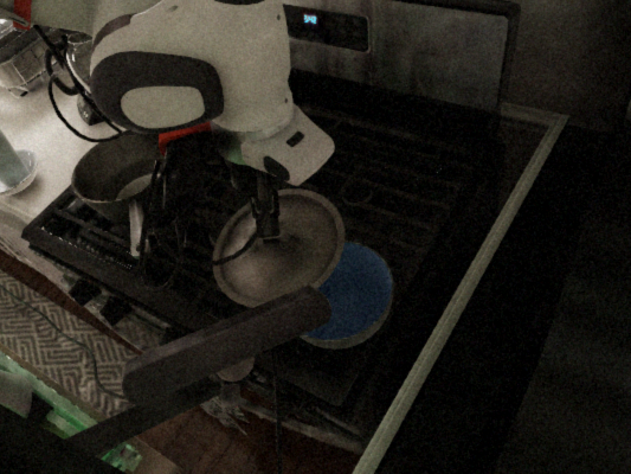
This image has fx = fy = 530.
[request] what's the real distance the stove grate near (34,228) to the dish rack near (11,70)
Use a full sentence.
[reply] Going straight from the stove grate near (34,228) to the dish rack near (11,70) covers 540 mm.
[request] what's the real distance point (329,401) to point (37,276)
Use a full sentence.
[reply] Going straight from point (329,401) to point (37,276) covers 1972 mm.
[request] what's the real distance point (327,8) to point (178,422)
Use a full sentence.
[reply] Going straight from point (327,8) to point (178,422) covers 1389 mm.
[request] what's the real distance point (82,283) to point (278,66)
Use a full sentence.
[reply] Going straight from point (82,283) to point (278,66) covers 761 mm.
